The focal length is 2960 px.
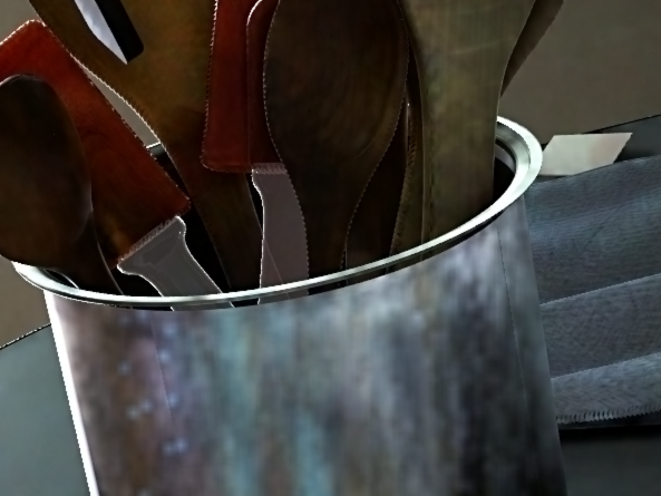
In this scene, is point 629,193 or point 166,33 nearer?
point 166,33

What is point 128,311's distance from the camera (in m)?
0.747

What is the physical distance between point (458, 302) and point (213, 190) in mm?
110

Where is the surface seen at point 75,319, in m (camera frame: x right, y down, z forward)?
(-0.066, 0.018, 0.765)

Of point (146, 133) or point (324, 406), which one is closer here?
point (324, 406)

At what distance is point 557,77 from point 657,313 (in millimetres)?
589

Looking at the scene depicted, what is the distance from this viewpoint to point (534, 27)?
2.686ft

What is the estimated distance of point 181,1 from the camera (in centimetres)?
85.1

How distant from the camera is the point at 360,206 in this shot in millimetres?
835

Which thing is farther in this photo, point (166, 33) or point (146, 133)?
point (146, 133)

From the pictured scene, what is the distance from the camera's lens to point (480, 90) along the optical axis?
80.6cm

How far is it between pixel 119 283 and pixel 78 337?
0.079 meters

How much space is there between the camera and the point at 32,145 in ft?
2.451

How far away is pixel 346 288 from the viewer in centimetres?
73.5

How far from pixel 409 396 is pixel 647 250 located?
1.229ft

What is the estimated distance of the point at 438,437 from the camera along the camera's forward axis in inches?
29.80

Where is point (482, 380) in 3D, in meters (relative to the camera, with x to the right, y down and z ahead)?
(0.039, 0.034, 0.763)
